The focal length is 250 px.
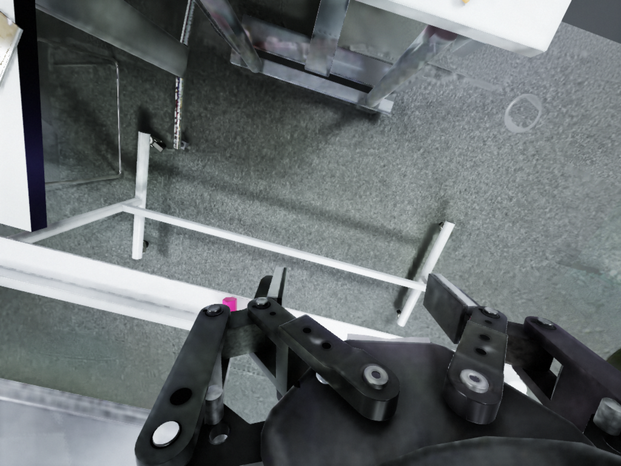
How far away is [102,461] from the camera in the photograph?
29.0 cm

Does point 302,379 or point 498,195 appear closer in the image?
point 302,379

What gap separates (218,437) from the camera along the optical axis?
0.228 feet

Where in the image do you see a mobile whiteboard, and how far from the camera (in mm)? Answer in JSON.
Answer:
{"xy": [65, 282], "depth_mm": 516}

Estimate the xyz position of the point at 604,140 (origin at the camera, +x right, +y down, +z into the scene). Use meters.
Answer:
(1.183, -0.372, 1.014)

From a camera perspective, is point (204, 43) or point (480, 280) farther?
point (480, 280)

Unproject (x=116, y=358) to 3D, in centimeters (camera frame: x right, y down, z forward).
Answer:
(-112.7, 73.2, 146.6)

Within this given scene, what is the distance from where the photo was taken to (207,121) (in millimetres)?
1023

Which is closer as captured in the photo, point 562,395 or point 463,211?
point 562,395

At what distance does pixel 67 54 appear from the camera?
37.59 inches

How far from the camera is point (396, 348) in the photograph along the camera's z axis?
8.8 centimetres

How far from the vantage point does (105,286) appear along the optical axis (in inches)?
20.45

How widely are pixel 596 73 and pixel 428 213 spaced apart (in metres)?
0.761

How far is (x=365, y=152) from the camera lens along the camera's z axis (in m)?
1.050

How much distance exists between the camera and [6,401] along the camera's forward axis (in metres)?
0.313

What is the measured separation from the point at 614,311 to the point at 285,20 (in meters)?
2.042

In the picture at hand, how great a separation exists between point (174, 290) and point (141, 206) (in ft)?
2.315

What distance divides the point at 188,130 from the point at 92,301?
77.4cm
